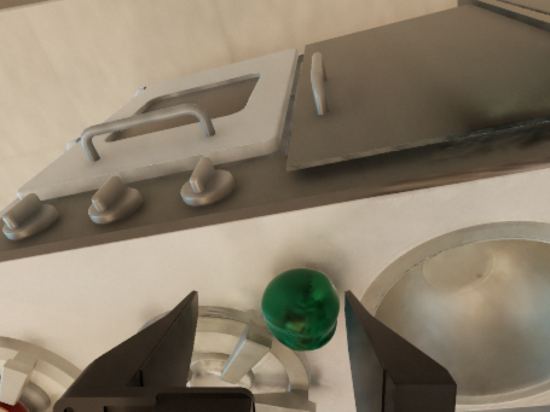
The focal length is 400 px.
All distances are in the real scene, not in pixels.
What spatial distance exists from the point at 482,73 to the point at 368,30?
11.37 inches

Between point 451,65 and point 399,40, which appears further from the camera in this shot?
point 399,40

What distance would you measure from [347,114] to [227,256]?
0.478ft

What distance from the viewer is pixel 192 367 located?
11.13 inches

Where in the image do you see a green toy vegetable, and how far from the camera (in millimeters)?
(290, 318), 208 millimeters

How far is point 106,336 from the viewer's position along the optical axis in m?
0.29

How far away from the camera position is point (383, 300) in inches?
11.44

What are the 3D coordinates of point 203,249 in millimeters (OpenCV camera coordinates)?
(-41, 25, 238)

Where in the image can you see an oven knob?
(114, 196)

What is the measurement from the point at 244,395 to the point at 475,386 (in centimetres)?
24.0

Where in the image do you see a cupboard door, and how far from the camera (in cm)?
[456, 77], 31.0 cm

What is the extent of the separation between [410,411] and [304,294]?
8.5 cm

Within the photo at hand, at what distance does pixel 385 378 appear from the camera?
0.14m

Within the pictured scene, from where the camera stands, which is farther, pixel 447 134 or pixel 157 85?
pixel 157 85

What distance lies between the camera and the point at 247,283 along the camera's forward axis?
0.25 metres

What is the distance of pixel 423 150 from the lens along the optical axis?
0.25m

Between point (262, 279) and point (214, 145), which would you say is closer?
point (262, 279)

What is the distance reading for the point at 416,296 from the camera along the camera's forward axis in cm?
31.2

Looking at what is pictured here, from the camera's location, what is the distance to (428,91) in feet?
0.99

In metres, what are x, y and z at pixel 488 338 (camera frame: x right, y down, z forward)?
(0.164, 0.101, 0.304)

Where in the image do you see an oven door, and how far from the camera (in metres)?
(166, 131), 0.393 metres
